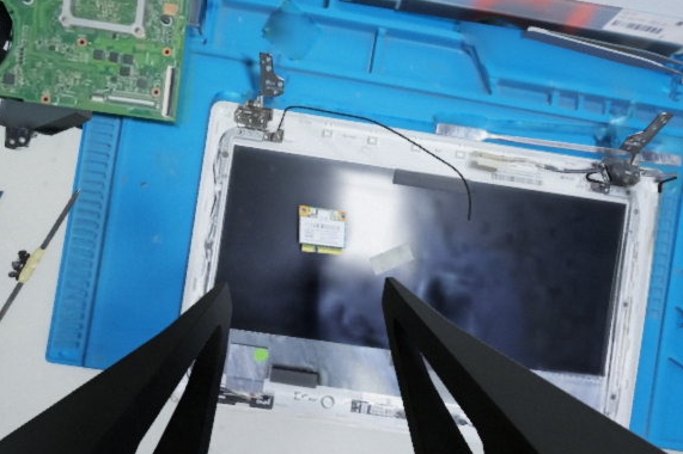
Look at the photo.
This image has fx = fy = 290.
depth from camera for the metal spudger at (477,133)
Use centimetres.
Approx. 19.5 centimetres
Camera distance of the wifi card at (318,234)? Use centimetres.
Approx. 18.7 centimetres
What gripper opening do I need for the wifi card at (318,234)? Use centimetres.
Approx. 3.1 centimetres
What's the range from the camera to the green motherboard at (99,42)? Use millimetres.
Approx. 171 millimetres
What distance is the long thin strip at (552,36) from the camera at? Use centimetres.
Approx. 19.2 centimetres
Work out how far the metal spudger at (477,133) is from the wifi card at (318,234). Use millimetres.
Approx. 127 millimetres
